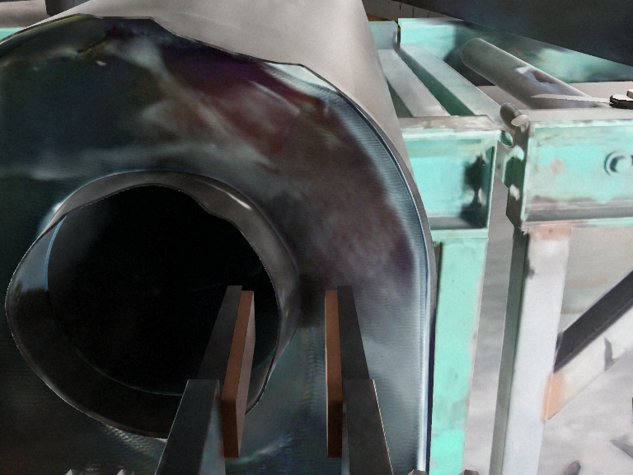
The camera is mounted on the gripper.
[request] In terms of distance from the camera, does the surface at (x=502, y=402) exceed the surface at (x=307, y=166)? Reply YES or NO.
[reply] YES
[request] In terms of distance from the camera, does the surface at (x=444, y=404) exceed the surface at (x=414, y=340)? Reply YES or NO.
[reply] YES
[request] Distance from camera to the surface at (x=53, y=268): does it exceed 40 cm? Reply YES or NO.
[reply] NO
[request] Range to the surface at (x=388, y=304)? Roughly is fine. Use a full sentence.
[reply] The surface at (x=388, y=304) has a depth from the camera of 20 cm.
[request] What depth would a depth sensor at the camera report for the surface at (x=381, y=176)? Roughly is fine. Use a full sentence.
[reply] Along the camera's viewing axis, the surface at (x=381, y=176) is 19 cm out.
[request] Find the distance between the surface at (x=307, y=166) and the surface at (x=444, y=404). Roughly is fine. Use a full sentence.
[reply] The surface at (x=444, y=404) lies at a distance from the surface at (x=307, y=166) of about 56 cm.
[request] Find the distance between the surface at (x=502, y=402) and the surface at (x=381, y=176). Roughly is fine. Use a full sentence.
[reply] The distance separating the surface at (x=502, y=402) and the surface at (x=381, y=176) is roughly 62 cm.
